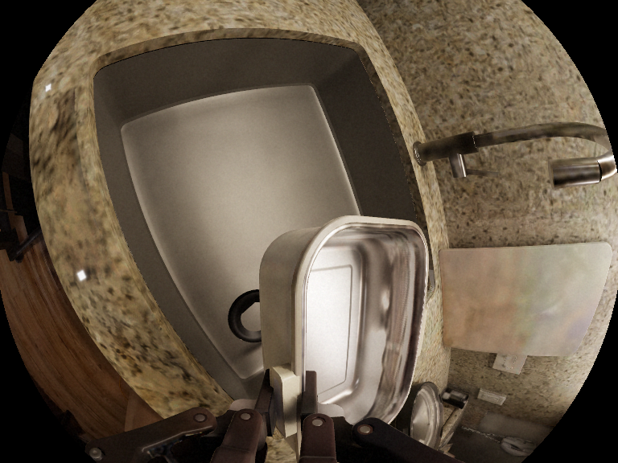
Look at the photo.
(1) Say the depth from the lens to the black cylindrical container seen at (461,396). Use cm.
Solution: 49.8 cm.
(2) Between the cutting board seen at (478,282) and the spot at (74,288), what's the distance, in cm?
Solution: 62.0 cm.
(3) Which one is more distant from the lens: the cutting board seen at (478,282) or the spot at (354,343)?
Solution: The cutting board seen at (478,282).
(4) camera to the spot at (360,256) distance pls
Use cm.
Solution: 18.7 cm.
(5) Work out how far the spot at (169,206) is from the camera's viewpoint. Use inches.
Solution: 11.6 in.
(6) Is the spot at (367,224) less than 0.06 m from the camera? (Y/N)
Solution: N.
